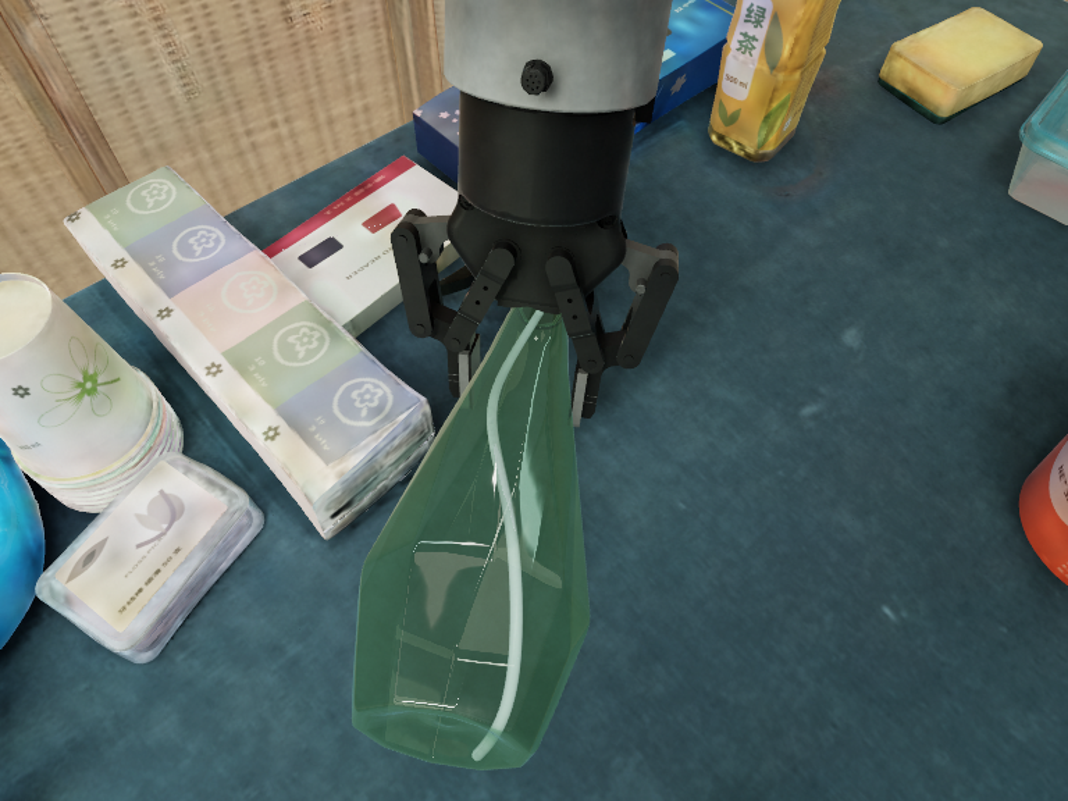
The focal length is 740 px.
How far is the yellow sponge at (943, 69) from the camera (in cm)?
59.2
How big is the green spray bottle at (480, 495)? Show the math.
Actual size ~ 19.6 cm
Edges: (463, 767), (491, 344)
Apparent size = sqrt((491 - 463)**2 + (767 - 344)**2) = 424 px
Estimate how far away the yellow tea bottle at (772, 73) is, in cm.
53.0
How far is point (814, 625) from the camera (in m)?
0.368
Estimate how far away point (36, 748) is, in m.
0.336
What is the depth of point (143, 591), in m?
0.345
